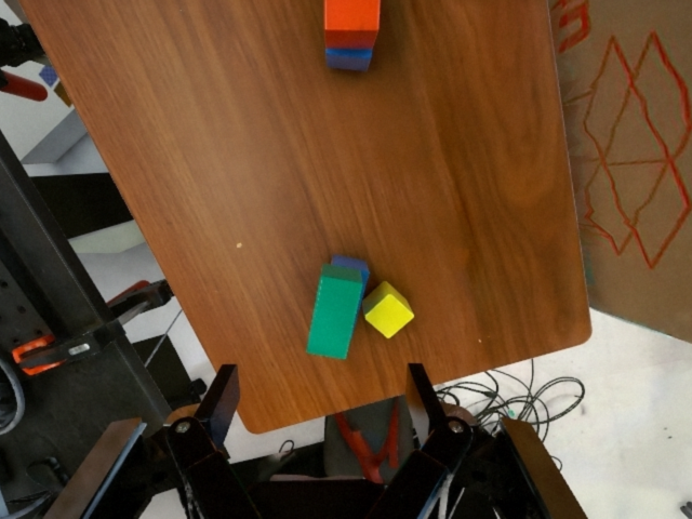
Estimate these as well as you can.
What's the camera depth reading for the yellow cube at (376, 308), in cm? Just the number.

24.9

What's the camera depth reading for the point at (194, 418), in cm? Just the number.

11.8

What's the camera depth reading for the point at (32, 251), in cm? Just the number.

26.9

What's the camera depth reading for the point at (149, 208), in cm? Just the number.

25.1

